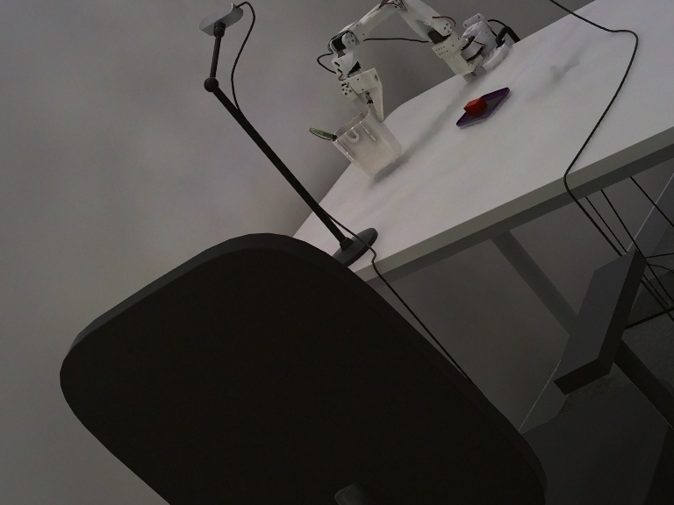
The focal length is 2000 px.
Prompt: How much distance separates the camera from the shallow container located at (x=501, y=95)? Reply in plain English.
Response: It's about 11.9ft away.

Prompt: distance from camera to the white container located at (x=382, y=149)? Reply in plain English.
Response: Roughly 12.2ft.

Prompt: Estimate the true distance between the shallow container located at (x=501, y=95) and the white container located at (x=382, y=149). Reply in plain English.
Response: Approximately 0.8ft.

